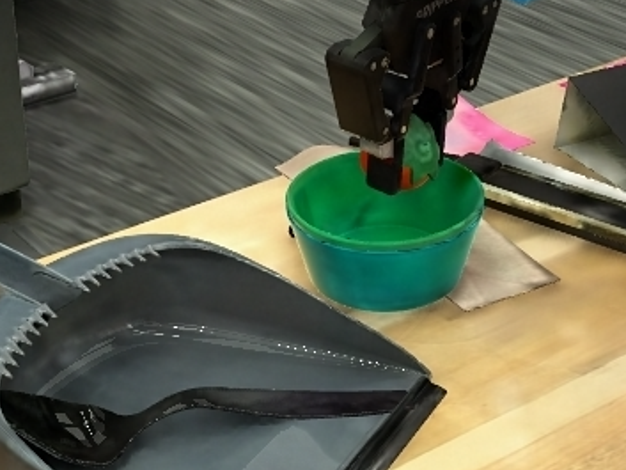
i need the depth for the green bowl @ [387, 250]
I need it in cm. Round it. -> 88 centimetres
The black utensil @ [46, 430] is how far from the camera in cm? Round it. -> 79 centimetres
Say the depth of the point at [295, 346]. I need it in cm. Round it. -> 87 centimetres
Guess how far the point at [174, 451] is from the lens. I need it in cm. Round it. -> 78 centimetres
